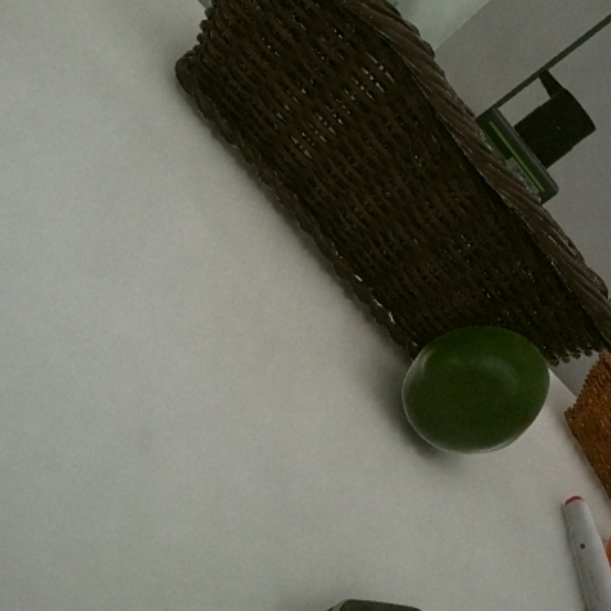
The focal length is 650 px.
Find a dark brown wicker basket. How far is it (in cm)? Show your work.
Location: (329, 197)
Opposite edges: (328, 259), (480, 131)
Span in the image = √((480 − 328)² + (259 − 131)²) = 199 px
Real span ≈ 9.9 cm
Distance = focal length × real span ÷ span in the image = 650 × 9.9 ÷ 199 = 32.3 cm
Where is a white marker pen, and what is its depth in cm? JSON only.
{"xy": [598, 578], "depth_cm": 35.9}
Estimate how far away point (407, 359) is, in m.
0.358
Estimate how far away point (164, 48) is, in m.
0.344
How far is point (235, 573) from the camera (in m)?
0.163
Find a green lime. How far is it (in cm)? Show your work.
Location: (501, 368)
Opposite edges: (402, 391), (548, 391)
Span in the image = 548 − 402 = 146 px
Real span ≈ 6.5 cm
Distance = focal length × real span ÷ span in the image = 650 × 6.5 ÷ 146 = 28.9 cm
